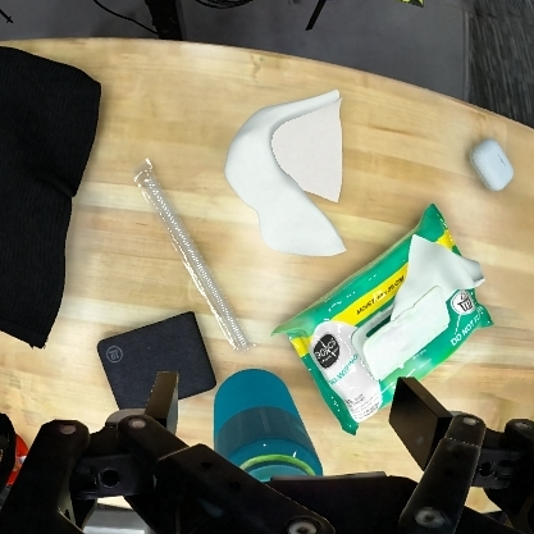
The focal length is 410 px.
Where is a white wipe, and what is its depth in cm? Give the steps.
Position in the image: (287, 165)
Edges: (281, 103), (286, 253)
Size in pixels = √((286 - 281)² + (253 - 103)²) = 150 px
Physical size ≈ 16.1 cm
Depth = focal length · physical size / size in pixels = 410 · 16.1 / 150 = 44.0 cm
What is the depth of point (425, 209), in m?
0.451
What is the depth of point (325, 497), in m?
0.081
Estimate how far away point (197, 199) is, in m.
0.444
